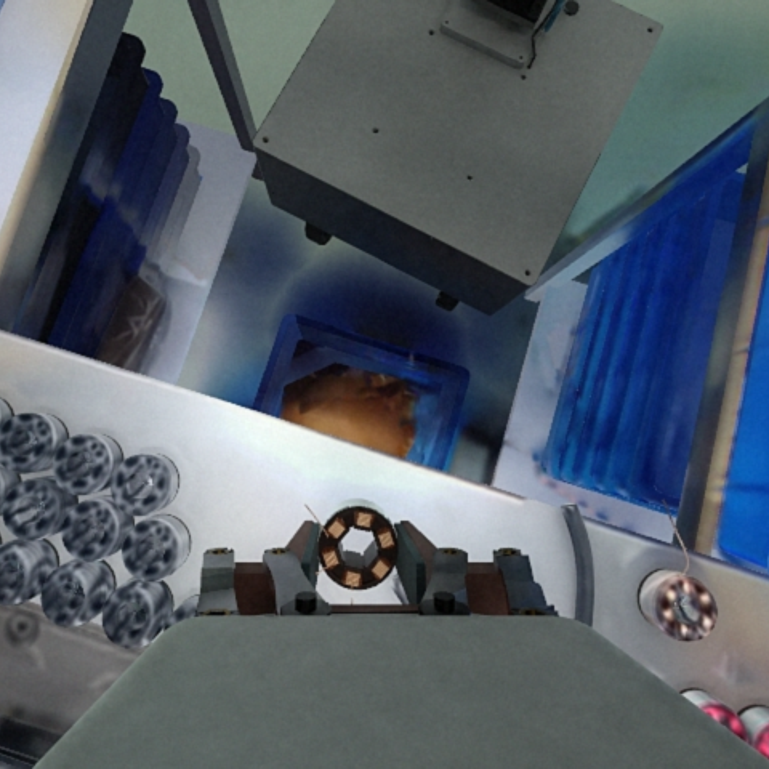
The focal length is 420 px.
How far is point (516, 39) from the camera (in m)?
0.743
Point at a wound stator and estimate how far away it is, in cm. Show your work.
Location: (378, 556)
Endpoints: (319, 549), (397, 538)
Span in the image = sqrt((397 - 319)**2 + (549 - 538)**2) = 79 px
Real span ~ 3.4 cm
Distance from the camera = focal length * real span / span in the image = 420 * 3.4 / 79 = 18.1 cm
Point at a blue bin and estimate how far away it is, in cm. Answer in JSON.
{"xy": [295, 348], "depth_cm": 109.1}
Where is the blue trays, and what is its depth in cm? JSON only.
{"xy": [146, 114], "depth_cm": 72.3}
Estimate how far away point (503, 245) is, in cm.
71.9
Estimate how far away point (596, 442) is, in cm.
76.6
